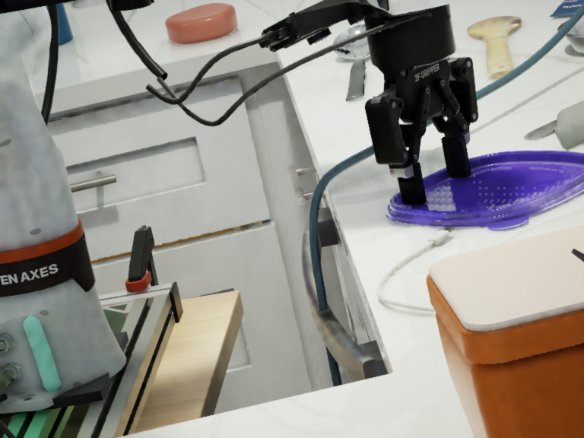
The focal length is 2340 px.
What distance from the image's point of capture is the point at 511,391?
40.90 inches

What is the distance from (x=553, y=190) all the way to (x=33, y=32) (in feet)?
1.818

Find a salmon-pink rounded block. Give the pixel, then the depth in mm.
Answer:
(192,29), 2980 mm

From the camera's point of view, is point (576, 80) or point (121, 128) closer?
point (576, 80)

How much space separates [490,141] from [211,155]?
810 mm

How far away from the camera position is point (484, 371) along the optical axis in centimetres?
104.0

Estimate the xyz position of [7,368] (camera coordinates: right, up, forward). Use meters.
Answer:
(-0.272, -0.143, 2.237)

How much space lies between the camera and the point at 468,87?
2074mm

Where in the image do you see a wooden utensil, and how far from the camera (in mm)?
(499, 34), 2624 mm

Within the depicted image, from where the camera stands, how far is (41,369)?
223.1 cm

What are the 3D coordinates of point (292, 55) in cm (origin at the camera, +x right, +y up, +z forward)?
(0.0, 19.4, 278.8)

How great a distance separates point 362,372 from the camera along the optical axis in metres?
1.963

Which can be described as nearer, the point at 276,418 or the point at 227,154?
the point at 276,418

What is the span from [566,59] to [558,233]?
53.15 inches

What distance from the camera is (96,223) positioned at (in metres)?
2.973

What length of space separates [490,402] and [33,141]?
1213 millimetres

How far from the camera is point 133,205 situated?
2.972 metres

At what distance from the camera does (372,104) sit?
1983mm

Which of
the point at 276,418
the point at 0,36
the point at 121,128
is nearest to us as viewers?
the point at 276,418
